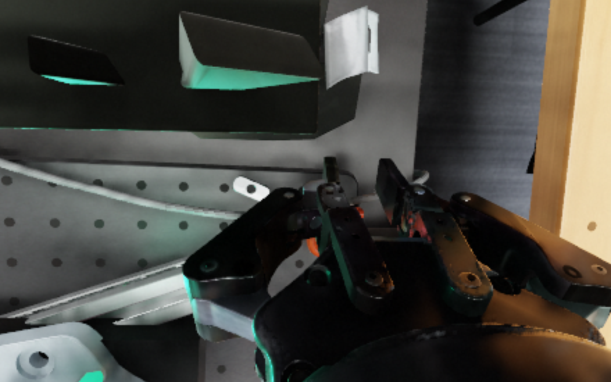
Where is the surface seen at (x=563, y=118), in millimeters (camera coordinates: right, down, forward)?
(189, -55, 206)

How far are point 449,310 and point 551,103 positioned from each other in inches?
8.80

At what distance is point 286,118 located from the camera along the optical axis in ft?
0.188

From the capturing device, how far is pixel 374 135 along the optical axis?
20.2cm

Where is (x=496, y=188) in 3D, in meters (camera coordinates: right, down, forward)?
(0.763, -0.022, 1.150)

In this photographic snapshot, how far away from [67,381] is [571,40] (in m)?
0.368

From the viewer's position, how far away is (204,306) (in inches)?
3.42

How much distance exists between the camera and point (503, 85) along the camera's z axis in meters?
1.069

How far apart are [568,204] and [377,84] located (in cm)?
16.7

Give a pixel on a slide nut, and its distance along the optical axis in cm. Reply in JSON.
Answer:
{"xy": [242, 186], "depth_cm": 18.3}

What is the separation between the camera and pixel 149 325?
17.1 cm

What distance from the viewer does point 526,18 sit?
1027mm

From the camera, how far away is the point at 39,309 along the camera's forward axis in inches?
7.09

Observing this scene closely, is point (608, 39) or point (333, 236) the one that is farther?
point (608, 39)

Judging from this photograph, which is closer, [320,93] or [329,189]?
[329,189]

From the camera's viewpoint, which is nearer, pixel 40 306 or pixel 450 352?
pixel 450 352

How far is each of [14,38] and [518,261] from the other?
15.0 centimetres

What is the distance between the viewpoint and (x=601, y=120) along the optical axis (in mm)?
202
